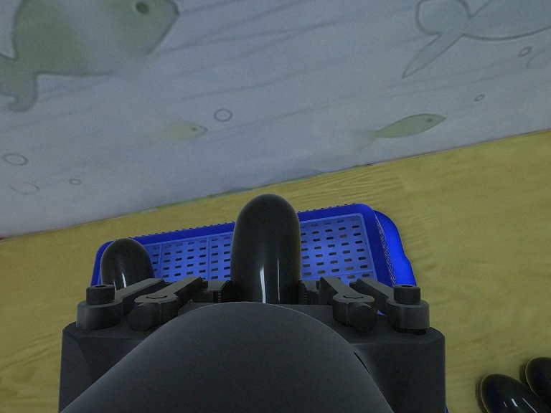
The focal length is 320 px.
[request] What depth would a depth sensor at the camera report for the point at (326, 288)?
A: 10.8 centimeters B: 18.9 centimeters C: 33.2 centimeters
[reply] A
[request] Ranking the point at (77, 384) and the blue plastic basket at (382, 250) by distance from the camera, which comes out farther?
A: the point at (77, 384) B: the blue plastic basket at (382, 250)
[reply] B
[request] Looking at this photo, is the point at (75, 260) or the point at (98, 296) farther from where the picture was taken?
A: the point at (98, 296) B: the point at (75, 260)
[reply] B
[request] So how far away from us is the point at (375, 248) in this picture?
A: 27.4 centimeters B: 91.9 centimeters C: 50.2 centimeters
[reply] A
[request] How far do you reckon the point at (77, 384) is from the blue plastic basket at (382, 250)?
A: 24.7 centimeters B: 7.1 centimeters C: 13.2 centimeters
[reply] A
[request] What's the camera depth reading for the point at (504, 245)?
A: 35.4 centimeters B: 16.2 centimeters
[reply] A
